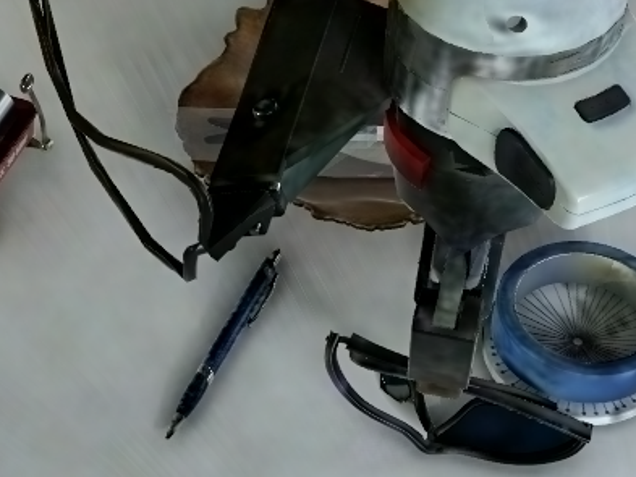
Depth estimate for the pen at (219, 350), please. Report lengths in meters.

0.774 m.

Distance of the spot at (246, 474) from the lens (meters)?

0.733 m.

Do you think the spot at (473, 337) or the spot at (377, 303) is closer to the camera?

The spot at (473, 337).

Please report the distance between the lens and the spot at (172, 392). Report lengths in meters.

0.767 m.

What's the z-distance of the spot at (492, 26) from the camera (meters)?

0.502 m.

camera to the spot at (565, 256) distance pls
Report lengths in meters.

0.796 m.

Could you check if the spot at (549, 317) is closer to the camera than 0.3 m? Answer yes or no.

No.

